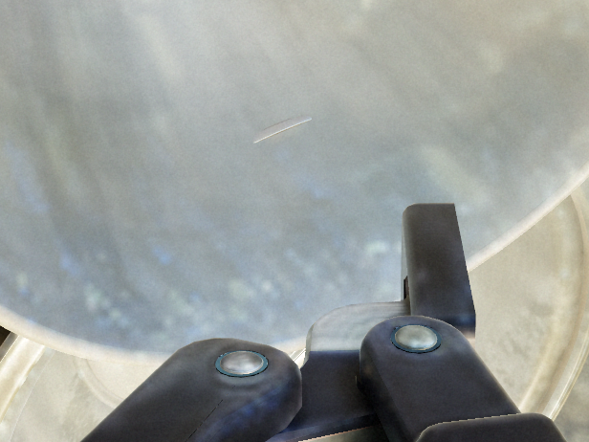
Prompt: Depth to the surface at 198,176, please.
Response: Approx. 29.0cm

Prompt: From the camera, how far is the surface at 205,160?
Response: Approx. 29.4cm

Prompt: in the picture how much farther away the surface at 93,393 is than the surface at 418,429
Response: Approx. 32.0cm

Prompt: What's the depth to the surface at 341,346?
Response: Approx. 13.4cm

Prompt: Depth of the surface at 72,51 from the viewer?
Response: Approx. 29.3cm

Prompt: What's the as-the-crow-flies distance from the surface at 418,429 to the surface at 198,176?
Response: Approx. 18.8cm

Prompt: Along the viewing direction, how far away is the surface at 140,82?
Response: Approx. 30.0cm

